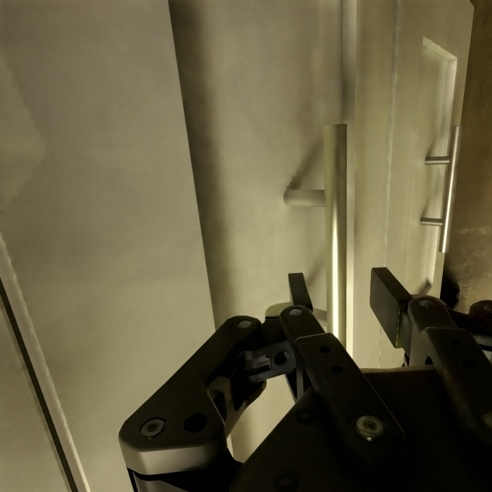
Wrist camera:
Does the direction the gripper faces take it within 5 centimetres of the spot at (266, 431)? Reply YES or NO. NO
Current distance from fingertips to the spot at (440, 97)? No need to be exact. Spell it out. Thirty-nine centimetres
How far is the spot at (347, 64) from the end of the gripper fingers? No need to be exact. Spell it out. Sixteen centimetres
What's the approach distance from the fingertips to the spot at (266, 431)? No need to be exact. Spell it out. Two centimetres
